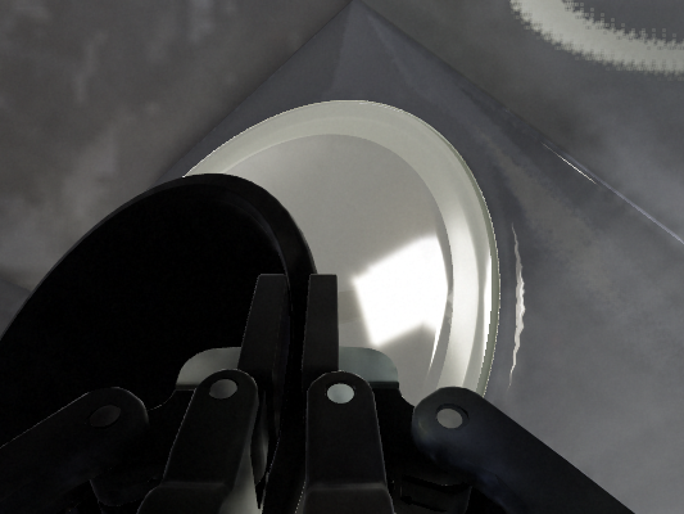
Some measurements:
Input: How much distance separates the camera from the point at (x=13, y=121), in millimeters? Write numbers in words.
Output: three hundred fifteen millimetres
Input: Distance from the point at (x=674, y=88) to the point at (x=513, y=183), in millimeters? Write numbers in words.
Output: eighty-eight millimetres
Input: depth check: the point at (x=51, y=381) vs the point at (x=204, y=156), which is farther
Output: the point at (x=204, y=156)
